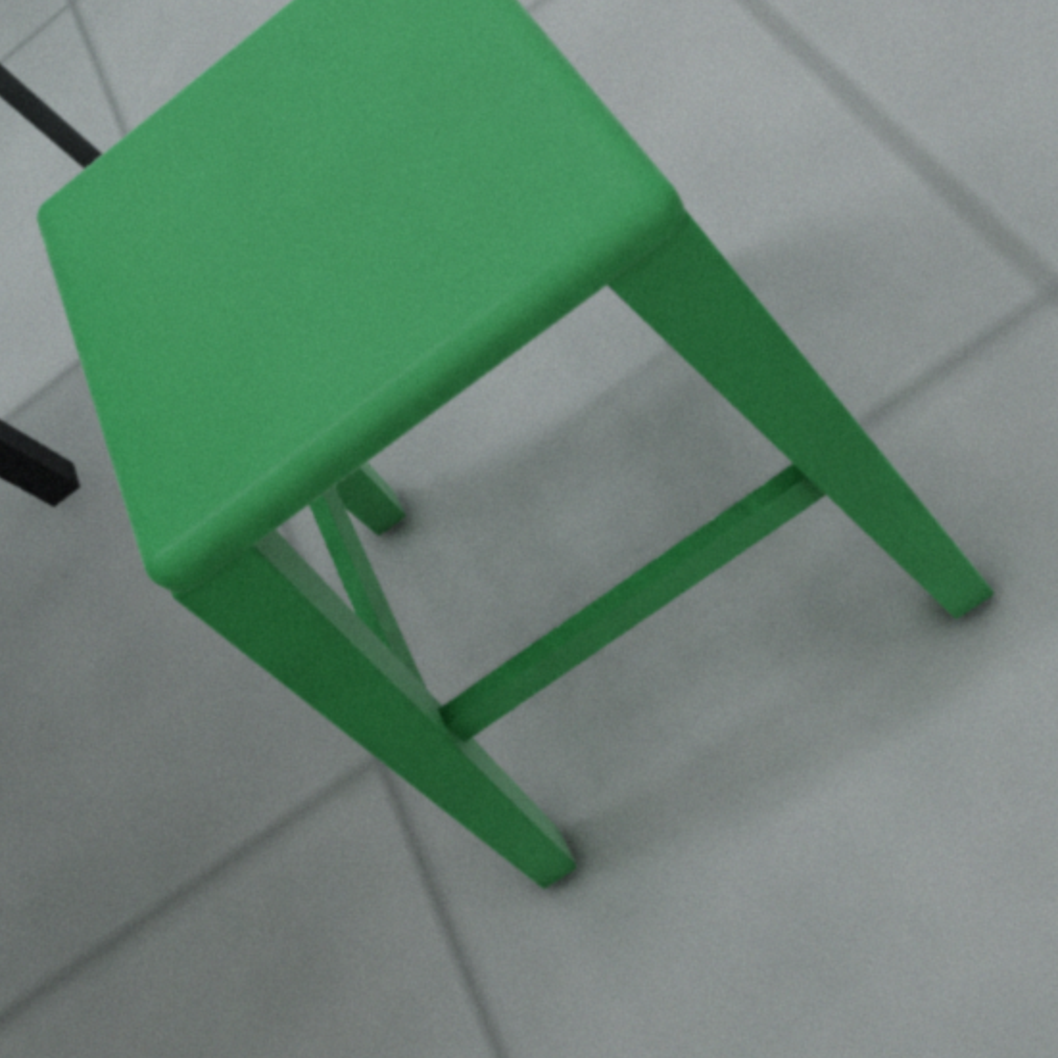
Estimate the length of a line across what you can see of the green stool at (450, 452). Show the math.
Real span ≈ 28.1 cm
Opposite edges: (224, 637), (710, 242)
Span in the image = √((710 - 224)² + (637 - 242)²) = 626 px
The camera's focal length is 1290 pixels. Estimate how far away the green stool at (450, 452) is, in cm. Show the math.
Depth = focal length · real span / span in the image = 1290 · 28.1 / 626 = 57.9 cm
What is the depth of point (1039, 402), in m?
0.873
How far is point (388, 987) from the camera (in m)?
0.909
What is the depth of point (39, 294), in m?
1.460
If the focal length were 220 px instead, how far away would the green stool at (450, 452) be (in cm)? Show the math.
Depth = focal length · real span / span in the image = 220 · 28.1 / 626 = 9.9 cm
